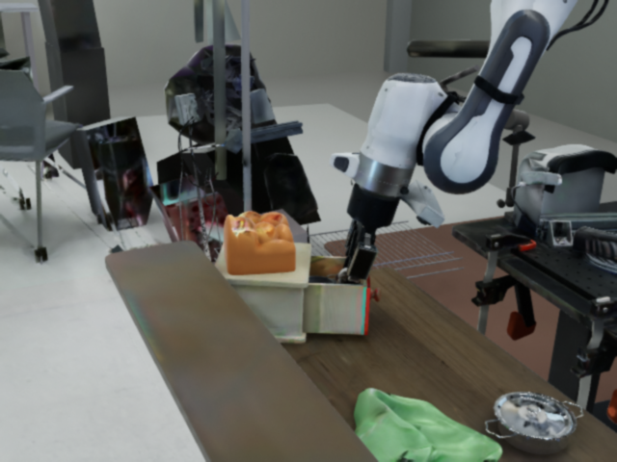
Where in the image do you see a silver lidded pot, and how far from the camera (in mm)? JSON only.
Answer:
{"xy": [528, 406], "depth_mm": 926}

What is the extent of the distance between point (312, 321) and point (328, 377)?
0.114 m

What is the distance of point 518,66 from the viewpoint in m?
0.940

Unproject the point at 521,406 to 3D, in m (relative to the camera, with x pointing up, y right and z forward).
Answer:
(-0.231, 0.279, 0.941)

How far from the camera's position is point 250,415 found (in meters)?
0.764

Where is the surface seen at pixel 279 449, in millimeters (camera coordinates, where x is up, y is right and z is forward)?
(-218, -29, 714)

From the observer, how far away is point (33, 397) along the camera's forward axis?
216.7cm

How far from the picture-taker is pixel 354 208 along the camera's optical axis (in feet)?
3.630

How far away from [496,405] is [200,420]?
406 mm

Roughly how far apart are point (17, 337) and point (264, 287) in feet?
5.568

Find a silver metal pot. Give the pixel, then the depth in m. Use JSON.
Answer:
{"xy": [559, 444], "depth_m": 0.898}

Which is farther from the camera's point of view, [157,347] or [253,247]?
[253,247]

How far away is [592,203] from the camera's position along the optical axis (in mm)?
1444

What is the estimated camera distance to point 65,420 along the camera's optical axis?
207.1 cm

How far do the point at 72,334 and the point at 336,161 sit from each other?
5.588 ft

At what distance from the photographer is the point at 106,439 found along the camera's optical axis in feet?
6.549

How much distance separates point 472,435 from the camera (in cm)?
91.1

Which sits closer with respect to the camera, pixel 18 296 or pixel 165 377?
pixel 165 377

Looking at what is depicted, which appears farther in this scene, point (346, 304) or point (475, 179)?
point (346, 304)
